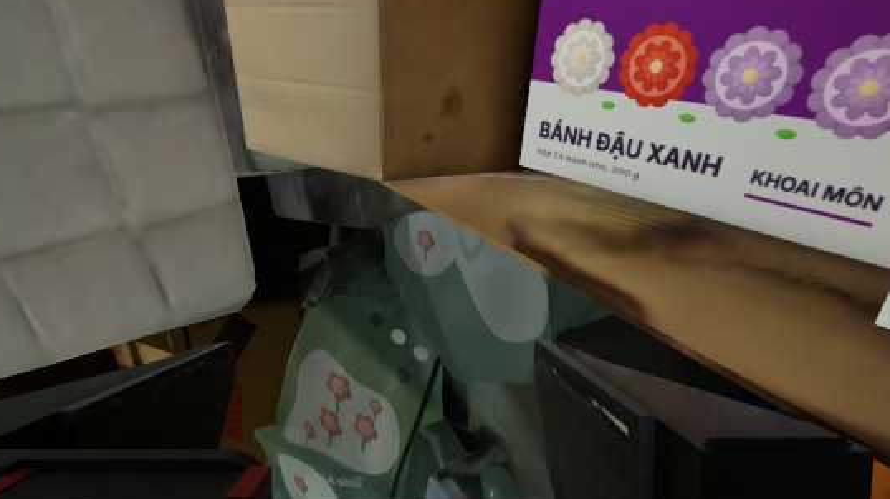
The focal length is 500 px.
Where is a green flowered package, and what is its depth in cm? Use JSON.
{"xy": [381, 377], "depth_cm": 73.2}
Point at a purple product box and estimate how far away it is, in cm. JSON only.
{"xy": [834, 96], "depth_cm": 24.5}
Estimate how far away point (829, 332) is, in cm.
21.2
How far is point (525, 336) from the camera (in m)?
0.523
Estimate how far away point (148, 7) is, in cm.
41.2
